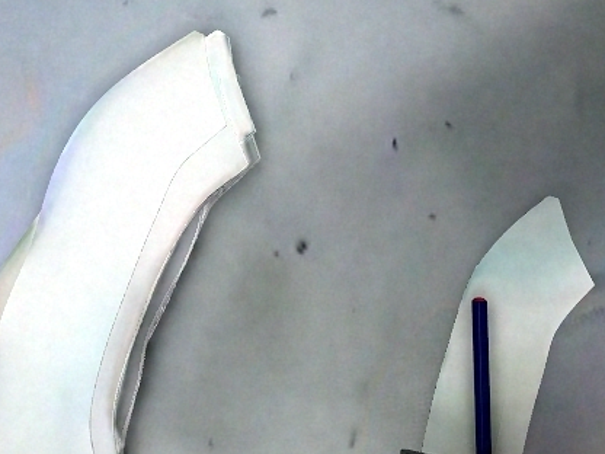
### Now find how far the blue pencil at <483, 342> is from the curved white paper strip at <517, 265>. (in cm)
4.3 cm

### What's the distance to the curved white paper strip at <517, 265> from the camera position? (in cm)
22.3 cm

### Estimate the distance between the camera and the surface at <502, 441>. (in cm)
22.2 cm

